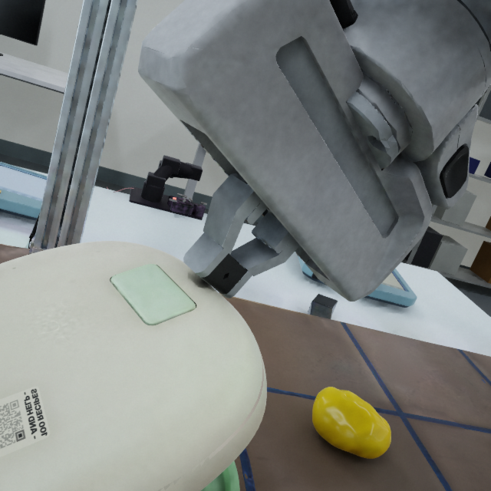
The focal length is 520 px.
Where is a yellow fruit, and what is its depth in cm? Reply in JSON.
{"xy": [350, 421], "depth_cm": 55.3}
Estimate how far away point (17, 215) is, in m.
1.060
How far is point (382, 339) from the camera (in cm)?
88.8
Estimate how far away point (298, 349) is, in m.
0.759
